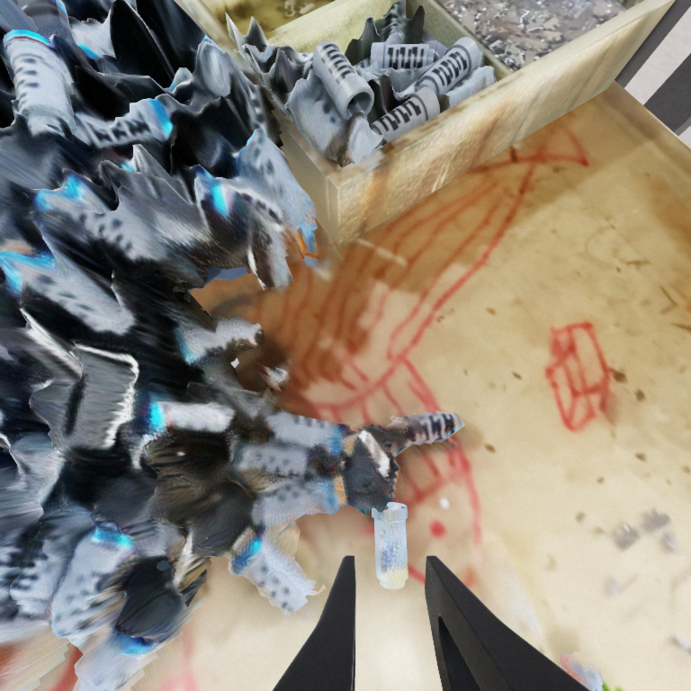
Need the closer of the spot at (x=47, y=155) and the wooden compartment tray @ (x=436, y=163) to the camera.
spot at (x=47, y=155)

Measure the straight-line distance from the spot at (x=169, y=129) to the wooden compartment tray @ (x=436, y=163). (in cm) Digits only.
10.7

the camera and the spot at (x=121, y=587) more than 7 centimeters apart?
yes

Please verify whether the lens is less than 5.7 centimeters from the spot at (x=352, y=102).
no

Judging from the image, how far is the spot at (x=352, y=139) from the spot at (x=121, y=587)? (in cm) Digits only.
17.2

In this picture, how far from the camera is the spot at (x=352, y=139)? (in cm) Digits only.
12.0

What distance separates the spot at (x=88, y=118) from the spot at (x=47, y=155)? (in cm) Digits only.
2.2

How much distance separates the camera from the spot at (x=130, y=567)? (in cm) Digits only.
10.9

